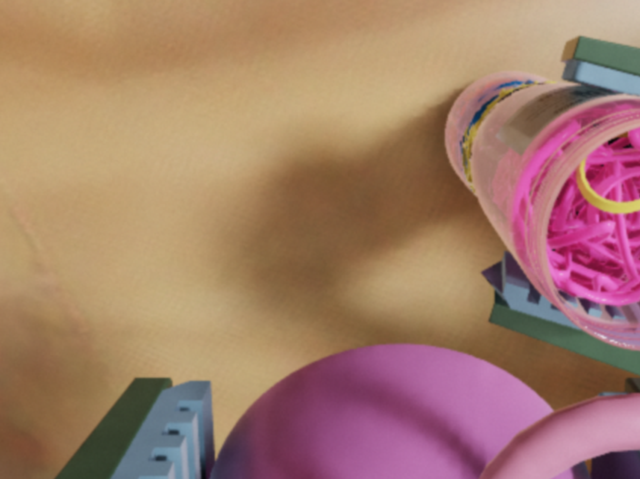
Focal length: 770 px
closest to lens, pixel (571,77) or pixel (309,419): pixel (309,419)
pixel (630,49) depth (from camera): 113 mm
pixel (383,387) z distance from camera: 63 mm
